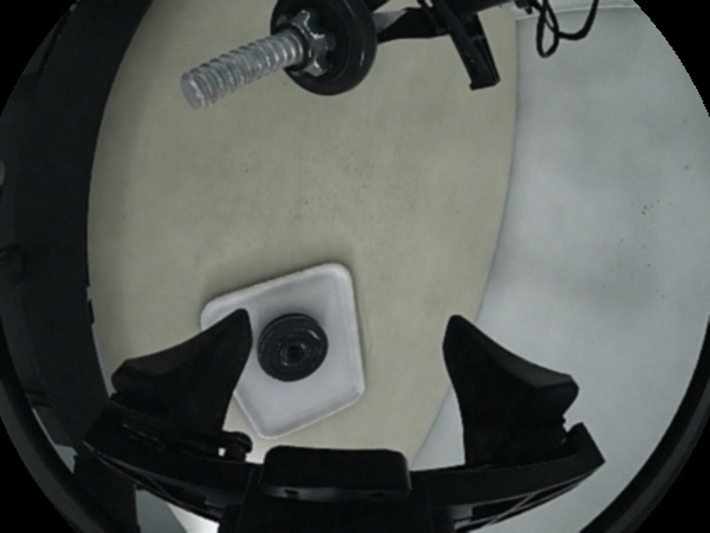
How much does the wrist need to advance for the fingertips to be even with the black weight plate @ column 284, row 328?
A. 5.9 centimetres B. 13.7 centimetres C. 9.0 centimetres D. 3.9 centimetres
B. 13.7 centimetres
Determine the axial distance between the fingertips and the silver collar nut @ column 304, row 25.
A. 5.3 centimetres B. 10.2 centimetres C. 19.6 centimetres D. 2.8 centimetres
A. 5.3 centimetres
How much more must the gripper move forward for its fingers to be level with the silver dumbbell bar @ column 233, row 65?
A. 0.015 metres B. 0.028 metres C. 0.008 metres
B. 0.028 metres
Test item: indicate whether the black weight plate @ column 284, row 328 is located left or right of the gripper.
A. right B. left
B. left
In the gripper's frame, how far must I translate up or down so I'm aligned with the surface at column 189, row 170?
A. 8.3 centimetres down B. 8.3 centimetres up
B. 8.3 centimetres up
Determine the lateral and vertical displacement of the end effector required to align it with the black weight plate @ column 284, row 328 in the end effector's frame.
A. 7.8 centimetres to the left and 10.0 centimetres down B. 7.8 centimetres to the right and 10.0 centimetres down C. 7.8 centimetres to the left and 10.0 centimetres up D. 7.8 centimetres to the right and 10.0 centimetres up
A. 7.8 centimetres to the left and 10.0 centimetres down
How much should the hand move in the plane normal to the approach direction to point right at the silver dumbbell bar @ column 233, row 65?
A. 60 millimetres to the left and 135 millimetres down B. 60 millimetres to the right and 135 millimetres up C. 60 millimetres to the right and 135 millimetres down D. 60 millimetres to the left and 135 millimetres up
D. 60 millimetres to the left and 135 millimetres up
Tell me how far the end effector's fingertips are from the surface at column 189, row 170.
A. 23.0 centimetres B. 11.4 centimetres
A. 23.0 centimetres
